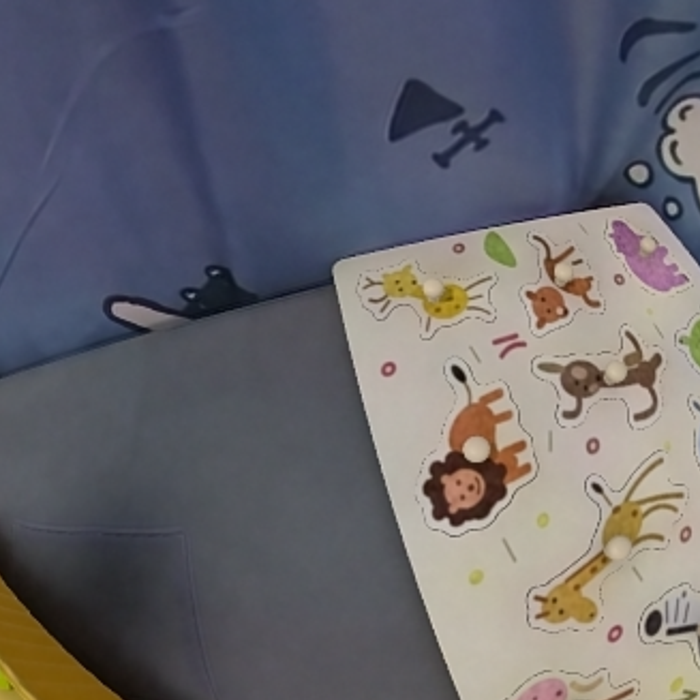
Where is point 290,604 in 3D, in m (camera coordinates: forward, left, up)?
(0.144, 0.028, -0.103)

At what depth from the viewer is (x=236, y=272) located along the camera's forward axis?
215 mm

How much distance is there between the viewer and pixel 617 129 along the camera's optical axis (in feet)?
0.620

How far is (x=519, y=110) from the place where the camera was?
0.175 meters

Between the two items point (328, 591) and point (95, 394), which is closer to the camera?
point (328, 591)

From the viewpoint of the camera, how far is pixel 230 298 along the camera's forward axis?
23.2 cm

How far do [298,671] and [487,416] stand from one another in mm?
134

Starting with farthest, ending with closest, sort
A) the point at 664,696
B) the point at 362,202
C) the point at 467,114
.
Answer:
the point at 362,202 → the point at 467,114 → the point at 664,696

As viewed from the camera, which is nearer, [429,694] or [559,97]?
[429,694]

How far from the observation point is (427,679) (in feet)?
0.397

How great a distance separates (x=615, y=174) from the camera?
220 mm

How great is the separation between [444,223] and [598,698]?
0.254 meters

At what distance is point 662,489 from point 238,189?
231 mm

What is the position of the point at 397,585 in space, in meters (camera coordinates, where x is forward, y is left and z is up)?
(0.142, -0.014, -0.093)

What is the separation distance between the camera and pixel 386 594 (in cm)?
14.1

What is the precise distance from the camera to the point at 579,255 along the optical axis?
0.651 feet

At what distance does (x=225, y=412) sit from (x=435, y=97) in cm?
17.8
